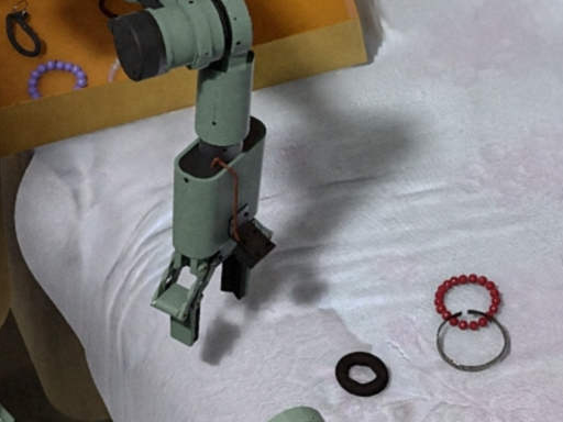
The red bead bracelet at (441, 292) is at a depth of 11.3 ft.
The camera's distance to the thick dark ring at (343, 370) comes out to 11.1 ft.
From the viewpoint of this photo, the spot at (411, 365) is 11.1 ft away.
Along the camera's viewing axis, the spot at (443, 382) is 11.1 ft out.
The distance from the camera to the spot at (208, 67) is 10.5 ft.
